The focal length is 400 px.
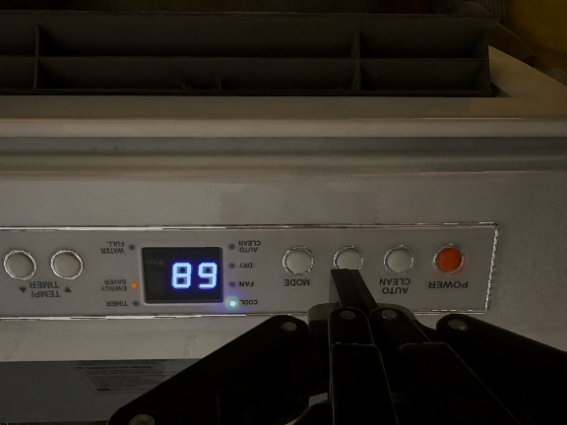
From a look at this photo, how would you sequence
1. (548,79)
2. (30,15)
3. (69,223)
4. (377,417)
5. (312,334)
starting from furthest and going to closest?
(548,79), (30,15), (69,223), (312,334), (377,417)

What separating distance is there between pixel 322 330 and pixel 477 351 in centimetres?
4.3

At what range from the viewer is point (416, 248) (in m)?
0.203

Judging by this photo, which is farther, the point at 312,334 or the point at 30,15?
the point at 30,15

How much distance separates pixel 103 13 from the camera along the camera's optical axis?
0.228 m

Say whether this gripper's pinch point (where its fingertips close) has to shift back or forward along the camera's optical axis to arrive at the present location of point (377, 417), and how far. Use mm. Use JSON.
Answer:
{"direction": "back", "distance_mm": 93}

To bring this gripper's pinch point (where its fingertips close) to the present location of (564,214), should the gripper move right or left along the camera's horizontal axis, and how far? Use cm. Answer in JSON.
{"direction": "right", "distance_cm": 11.6}

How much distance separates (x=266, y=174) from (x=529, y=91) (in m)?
0.163

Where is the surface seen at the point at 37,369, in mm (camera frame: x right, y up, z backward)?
(-151, -97, -244)

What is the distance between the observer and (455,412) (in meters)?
0.077

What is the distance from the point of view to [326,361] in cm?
11.5

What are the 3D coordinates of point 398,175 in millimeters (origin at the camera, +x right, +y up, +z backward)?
(55, 18, -196)

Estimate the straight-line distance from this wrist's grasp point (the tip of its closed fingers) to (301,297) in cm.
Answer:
4.3

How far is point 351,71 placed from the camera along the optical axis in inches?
9.75

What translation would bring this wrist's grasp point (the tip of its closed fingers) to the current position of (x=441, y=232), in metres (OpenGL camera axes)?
(0.054, 0.023, -0.034)

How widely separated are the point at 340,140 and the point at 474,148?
71 mm

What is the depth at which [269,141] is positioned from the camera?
0.206m

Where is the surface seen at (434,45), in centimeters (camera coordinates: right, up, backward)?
(9.5, 10.5, -25.5)

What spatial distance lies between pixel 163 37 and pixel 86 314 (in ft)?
0.542

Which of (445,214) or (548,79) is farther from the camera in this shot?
(548,79)

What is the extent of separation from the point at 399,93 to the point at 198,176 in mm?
131

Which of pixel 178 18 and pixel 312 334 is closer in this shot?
pixel 312 334

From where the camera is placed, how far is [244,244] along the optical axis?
0.198 m

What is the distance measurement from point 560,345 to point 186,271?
0.205 metres

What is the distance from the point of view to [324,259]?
0.663 feet

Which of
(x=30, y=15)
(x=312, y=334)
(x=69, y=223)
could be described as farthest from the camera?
(x=30, y=15)

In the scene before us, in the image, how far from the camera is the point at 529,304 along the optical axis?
21.5cm
